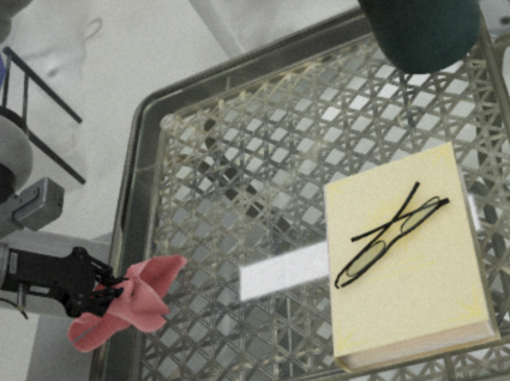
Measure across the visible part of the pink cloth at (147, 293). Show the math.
Actual size ≈ 16.7 cm
Opposite edges: (89, 350), (185, 258)
Apparent size = sqrt((185 - 89)^2 + (350 - 258)^2) = 133 px
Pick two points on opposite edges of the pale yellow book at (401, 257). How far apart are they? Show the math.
Actual size ≈ 16.2 cm
Opposite edges: (329, 274), (477, 240)
Apparent size = sqrt((477 - 329)^2 + (274 - 240)^2) = 152 px
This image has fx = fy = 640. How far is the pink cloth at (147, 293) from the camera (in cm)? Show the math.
Distance = focal length * actual size / apparent size = 640 * 16.7 / 133 = 80.4 cm
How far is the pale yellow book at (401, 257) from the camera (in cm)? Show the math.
Distance = focal length * actual size / apparent size = 640 * 16.2 / 152 = 68.2 cm
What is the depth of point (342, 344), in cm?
63.8
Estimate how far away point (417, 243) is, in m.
0.662
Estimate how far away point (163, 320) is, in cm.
82.1
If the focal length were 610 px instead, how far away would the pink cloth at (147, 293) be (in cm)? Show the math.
Distance = focal length * actual size / apparent size = 610 * 16.7 / 133 = 76.6 cm
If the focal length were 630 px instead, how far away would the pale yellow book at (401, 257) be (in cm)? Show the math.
Distance = focal length * actual size / apparent size = 630 * 16.2 / 152 = 67.1 cm
